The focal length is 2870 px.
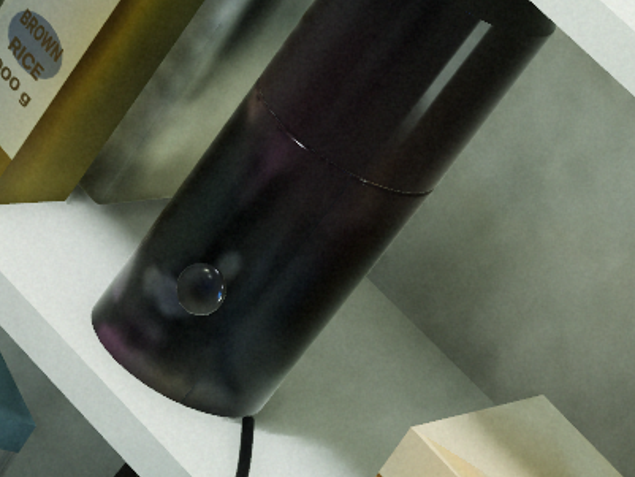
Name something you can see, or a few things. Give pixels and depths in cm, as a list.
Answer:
- black cord [247, 447]: 117.6 cm
- tall rice box [43, 102]: 120.0 cm

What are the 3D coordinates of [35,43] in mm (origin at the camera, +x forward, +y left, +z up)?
(1202, 118, 82)

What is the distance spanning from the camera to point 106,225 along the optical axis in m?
1.275

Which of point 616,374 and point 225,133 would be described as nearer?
point 225,133

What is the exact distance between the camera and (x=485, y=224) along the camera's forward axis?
1.348 meters

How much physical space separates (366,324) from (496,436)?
203 mm

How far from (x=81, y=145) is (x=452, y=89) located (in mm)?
204

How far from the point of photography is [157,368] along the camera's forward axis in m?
1.178

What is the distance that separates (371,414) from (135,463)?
150mm

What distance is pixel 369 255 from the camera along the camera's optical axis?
116.5 cm

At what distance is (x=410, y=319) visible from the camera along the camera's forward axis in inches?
54.08

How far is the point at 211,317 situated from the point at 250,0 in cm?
15.7

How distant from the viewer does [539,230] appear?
52.46 inches

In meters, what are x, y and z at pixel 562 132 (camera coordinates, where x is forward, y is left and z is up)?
(1.322, -0.113, 0.049)

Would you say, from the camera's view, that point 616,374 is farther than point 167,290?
Yes

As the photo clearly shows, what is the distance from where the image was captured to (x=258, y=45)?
4.195 ft

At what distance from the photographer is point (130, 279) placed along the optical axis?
46.51 inches
